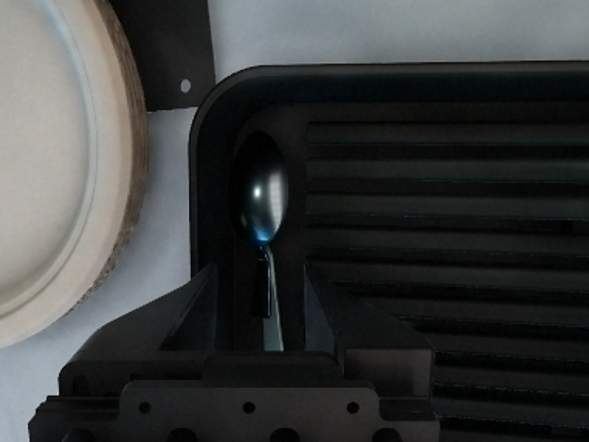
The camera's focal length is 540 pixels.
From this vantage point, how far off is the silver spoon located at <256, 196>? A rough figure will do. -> 22 cm
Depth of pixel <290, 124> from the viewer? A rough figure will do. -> 24 cm
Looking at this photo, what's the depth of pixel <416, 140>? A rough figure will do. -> 22 cm
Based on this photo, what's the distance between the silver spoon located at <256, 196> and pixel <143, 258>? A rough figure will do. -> 8 cm
